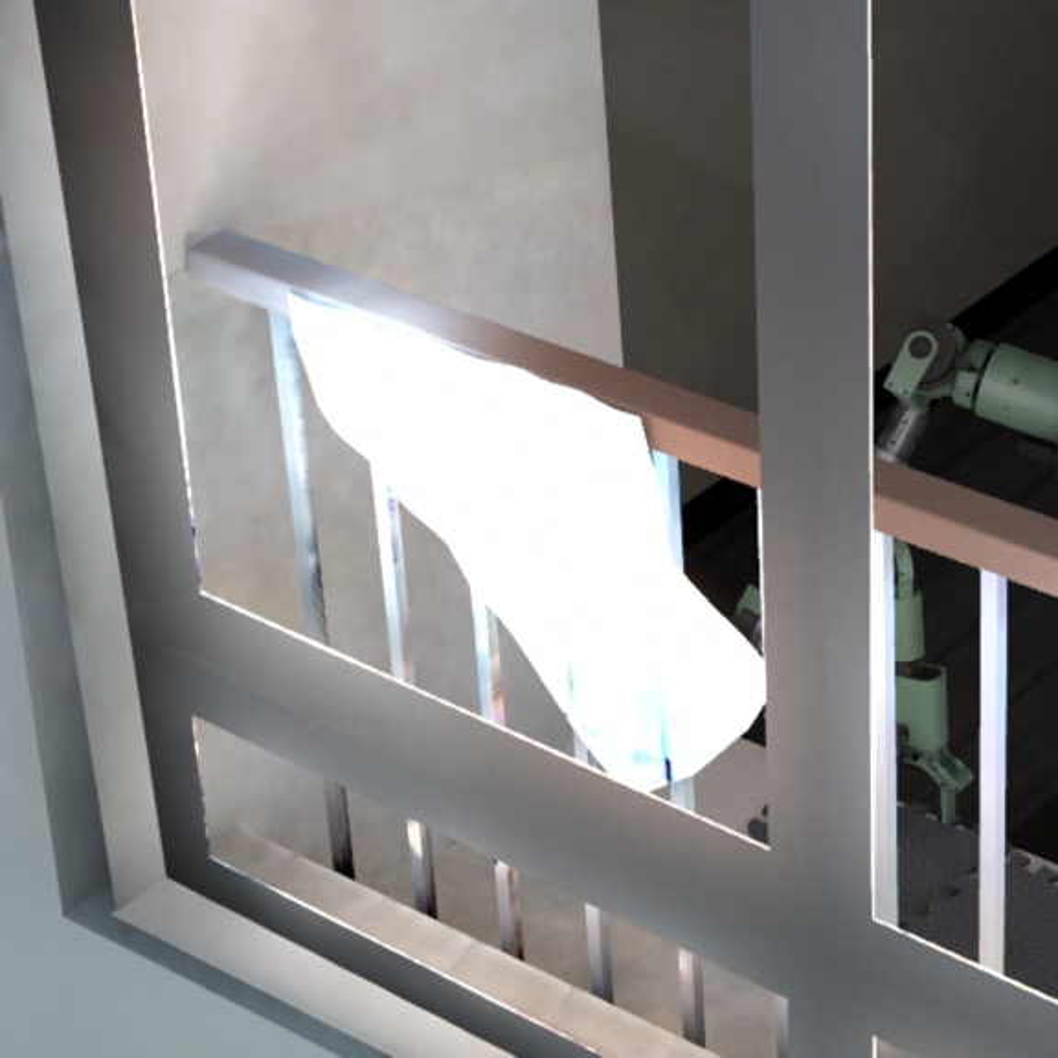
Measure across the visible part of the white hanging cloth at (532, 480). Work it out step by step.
Physical size ≈ 50.0 cm
Edges: (421, 339), (736, 738)
Apparent size = √((736 − 421)² + (738 − 339)²) = 508 px
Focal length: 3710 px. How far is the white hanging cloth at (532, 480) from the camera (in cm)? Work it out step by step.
Depth = focal length × physical size / apparent size = 3710 × 50.0 / 508 = 365.2 cm
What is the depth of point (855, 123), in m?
2.968
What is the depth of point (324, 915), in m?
3.942
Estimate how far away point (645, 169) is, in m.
5.711
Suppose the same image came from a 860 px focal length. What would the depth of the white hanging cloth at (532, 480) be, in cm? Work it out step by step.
Depth = focal length × physical size / apparent size = 860 × 50.0 / 508 = 84.6 cm
